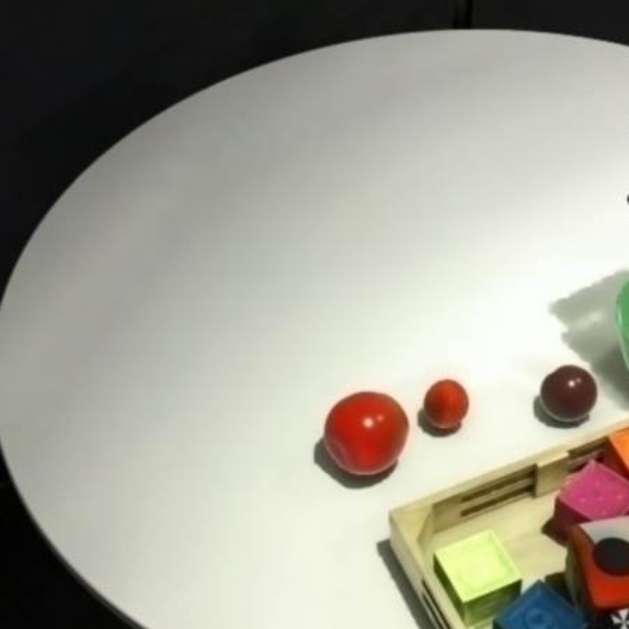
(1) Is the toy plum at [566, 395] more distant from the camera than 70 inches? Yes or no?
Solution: no
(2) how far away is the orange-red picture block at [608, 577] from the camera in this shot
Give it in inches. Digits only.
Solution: 33.4
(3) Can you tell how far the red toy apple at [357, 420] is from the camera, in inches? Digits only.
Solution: 39.4
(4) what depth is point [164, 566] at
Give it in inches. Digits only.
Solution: 39.1
